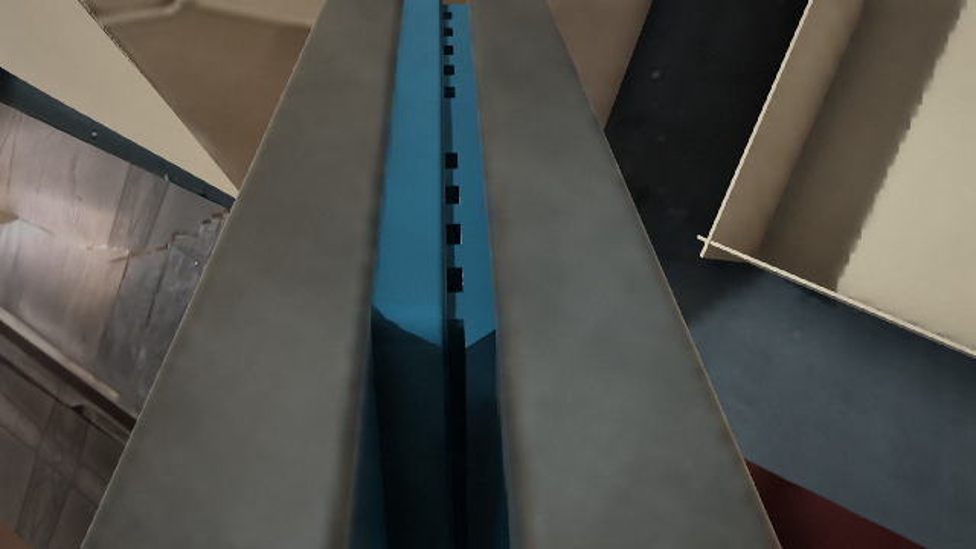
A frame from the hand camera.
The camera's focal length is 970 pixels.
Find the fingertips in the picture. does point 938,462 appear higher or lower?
lower
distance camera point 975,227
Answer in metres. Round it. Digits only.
0.24
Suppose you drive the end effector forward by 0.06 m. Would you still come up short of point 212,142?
yes
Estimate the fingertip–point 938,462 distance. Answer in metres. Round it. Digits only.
0.21
